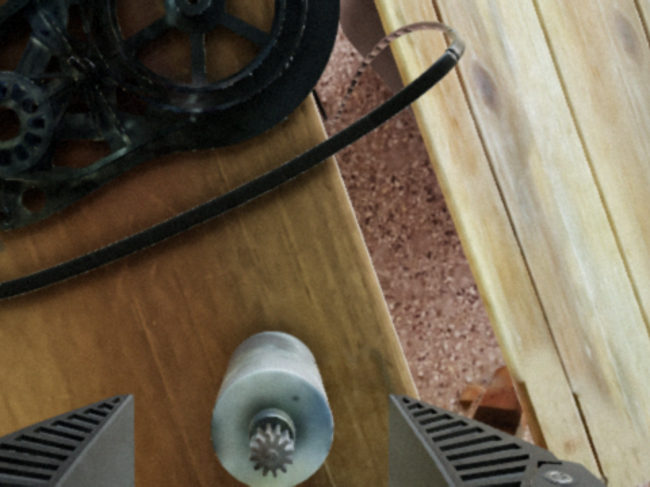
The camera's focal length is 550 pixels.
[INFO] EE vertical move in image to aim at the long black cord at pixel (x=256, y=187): Up.
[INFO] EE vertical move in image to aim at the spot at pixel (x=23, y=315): Up.
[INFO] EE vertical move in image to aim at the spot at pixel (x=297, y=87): Up.
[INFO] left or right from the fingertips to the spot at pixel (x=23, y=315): Left.
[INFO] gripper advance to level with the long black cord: 5.6 cm.
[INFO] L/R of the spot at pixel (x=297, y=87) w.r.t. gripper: Right.
